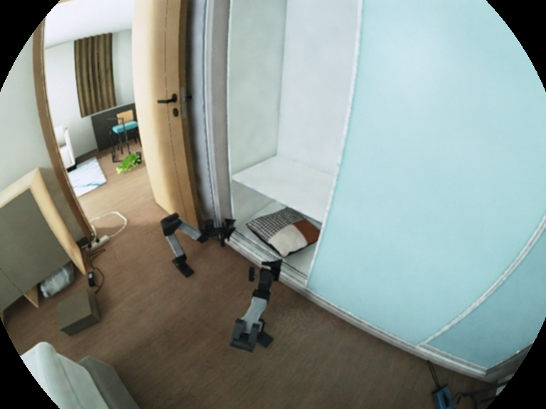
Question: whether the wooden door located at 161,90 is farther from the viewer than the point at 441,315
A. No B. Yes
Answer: B

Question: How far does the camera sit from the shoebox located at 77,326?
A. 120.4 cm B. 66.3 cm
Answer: B

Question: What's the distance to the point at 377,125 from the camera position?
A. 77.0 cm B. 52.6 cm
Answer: B

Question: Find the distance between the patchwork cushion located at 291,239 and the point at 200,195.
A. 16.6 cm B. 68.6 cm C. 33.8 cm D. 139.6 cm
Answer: B

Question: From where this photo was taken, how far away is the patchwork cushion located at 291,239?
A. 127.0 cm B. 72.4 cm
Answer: A

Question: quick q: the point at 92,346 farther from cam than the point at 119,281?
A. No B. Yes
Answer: A

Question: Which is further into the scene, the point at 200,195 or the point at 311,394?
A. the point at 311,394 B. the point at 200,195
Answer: B

